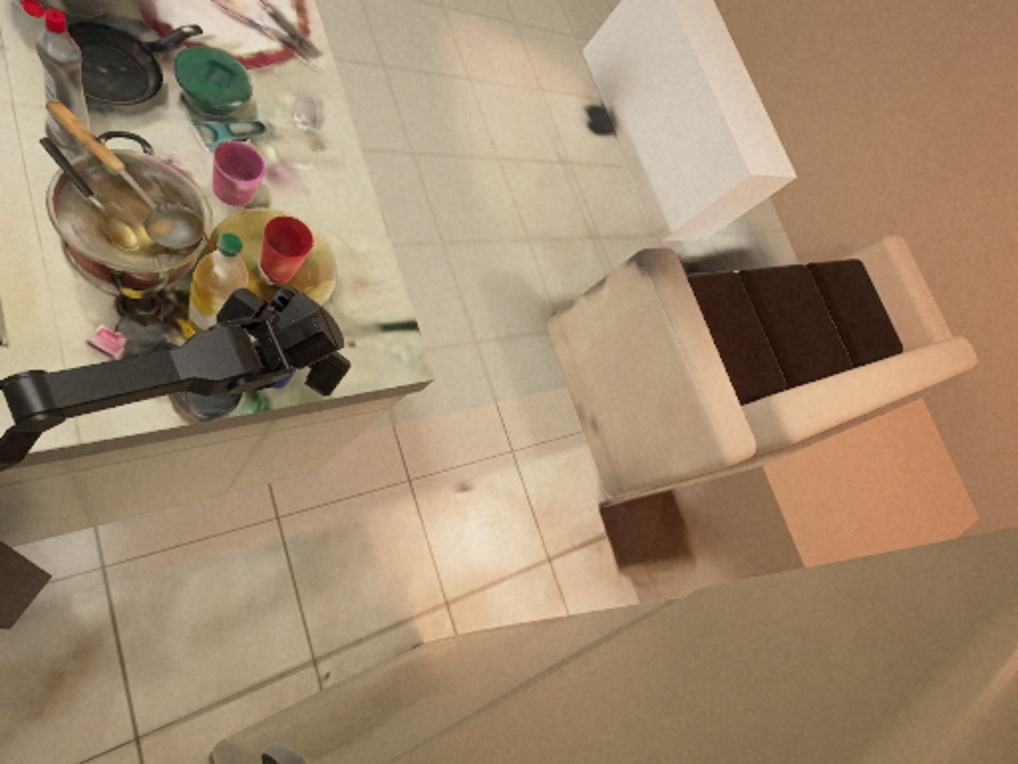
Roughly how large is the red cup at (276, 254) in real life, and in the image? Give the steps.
True size: about 12.8 cm
Endpoints: (262, 276), (299, 221)
Size in pixels = sqrt((299 - 262)^2 + (276 - 221)^2) = 66 px
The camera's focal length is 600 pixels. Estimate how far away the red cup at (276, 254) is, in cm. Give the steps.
Depth = focal length * true size / size in pixels = 600 * 12.8 / 66 = 116.4 cm
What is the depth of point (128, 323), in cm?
96.7
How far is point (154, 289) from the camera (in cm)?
94.5
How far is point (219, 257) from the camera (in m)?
0.871
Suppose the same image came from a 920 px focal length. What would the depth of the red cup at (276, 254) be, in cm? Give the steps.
Depth = focal length * true size / size in pixels = 920 * 12.8 / 66 = 178.4 cm
